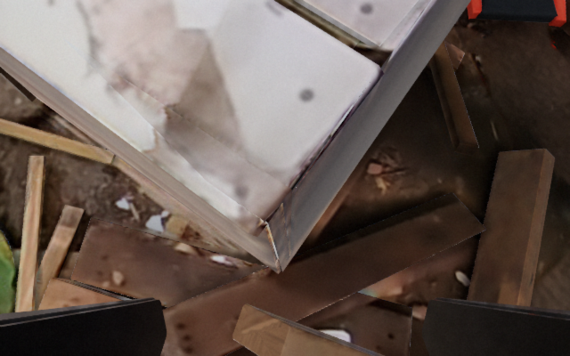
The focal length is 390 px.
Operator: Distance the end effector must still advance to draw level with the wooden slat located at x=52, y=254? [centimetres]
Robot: The wooden slat located at x=52, y=254: 27.6 cm.
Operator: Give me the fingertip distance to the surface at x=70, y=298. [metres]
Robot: It measures 0.385 m.
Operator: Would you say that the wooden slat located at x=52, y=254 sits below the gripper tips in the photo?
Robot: No.
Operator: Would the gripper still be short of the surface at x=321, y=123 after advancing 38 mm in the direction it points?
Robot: yes
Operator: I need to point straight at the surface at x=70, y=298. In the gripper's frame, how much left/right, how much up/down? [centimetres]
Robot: Move the gripper 21.8 cm left and 22.2 cm down.
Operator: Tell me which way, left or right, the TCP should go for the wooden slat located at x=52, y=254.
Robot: Easy: left.
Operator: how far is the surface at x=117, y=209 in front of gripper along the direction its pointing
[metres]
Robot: Roughly 0.325 m ahead of the tips.
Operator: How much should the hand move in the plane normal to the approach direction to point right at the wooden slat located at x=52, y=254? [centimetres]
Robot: You'd move 25.8 cm left and 20.7 cm down.
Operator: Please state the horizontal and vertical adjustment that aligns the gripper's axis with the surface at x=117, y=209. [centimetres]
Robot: To line the gripper up with the surface at x=117, y=209 in its own frame, it should move 20.0 cm left and 17.9 cm down.
